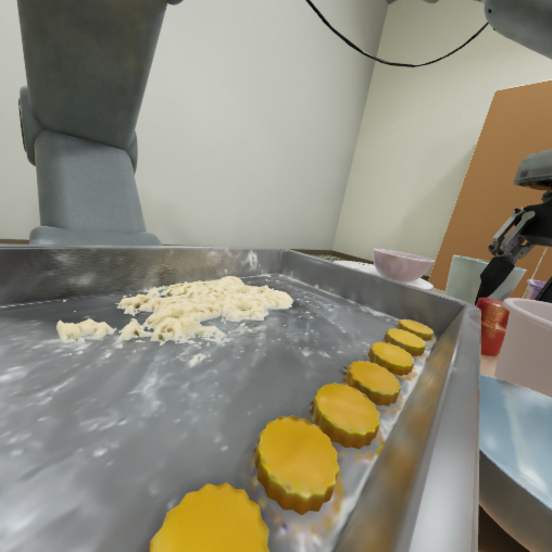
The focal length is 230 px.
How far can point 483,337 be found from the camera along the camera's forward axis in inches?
9.99

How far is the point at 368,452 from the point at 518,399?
0.095 meters

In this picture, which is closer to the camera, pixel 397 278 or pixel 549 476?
pixel 549 476

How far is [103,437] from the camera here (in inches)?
4.08

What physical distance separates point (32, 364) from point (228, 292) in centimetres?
16.5

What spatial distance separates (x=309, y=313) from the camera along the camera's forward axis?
278 millimetres

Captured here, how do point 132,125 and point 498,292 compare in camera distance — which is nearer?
point 498,292

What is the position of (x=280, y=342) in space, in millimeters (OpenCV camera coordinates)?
(5, 59, 204)

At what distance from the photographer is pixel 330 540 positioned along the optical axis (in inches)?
3.24

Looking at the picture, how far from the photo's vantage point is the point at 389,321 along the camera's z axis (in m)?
0.298

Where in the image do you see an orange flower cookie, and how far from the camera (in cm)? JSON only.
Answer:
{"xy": [298, 469], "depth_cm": 9.5}

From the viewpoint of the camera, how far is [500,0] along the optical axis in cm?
29.6

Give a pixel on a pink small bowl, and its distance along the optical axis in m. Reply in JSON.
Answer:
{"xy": [408, 262], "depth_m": 0.321}

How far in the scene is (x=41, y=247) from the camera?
0.662ft

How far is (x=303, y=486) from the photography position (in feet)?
0.293

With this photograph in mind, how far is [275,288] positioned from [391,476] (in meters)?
0.276

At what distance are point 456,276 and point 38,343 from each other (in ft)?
1.570

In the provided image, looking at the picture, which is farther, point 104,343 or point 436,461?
point 104,343

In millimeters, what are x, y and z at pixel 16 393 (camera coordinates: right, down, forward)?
(-130, 59, 117)
